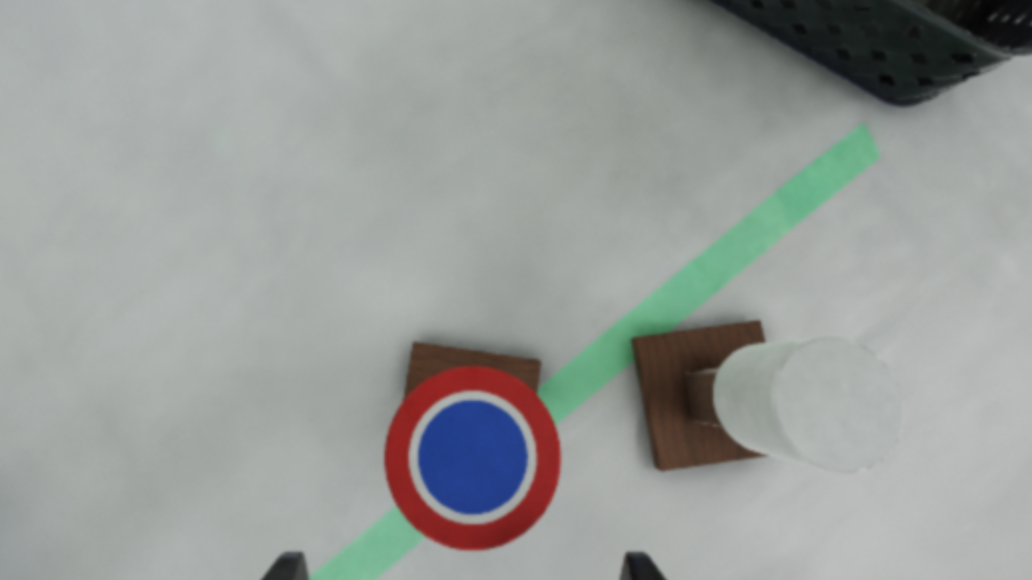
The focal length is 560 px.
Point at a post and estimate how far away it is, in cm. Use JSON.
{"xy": [803, 417], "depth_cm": 16.7}
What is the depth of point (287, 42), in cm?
29.6
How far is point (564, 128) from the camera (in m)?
0.287
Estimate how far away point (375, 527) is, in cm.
25.2
